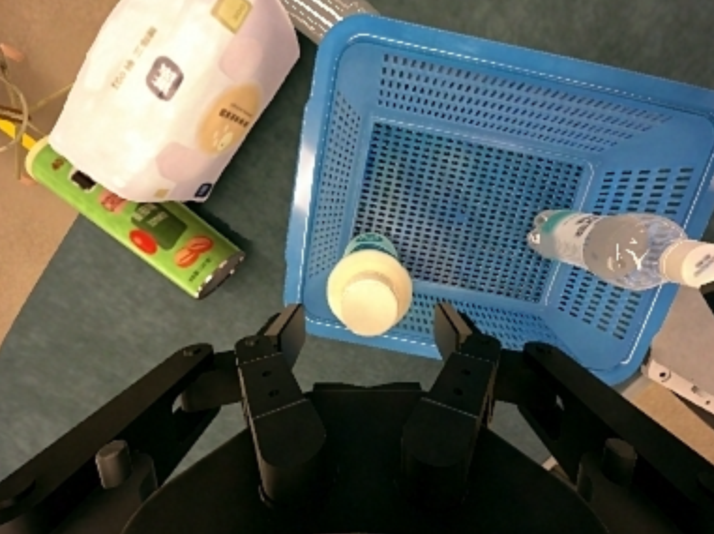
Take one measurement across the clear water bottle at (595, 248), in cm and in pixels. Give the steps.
Real span ≈ 12.9 cm
Endpoints: (530, 246), (663, 252)
Span in the image = √((663 - 530)² + (252 - 246)²) = 133 px
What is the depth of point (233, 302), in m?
0.367
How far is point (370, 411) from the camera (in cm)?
7.1
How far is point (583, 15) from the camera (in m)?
0.298
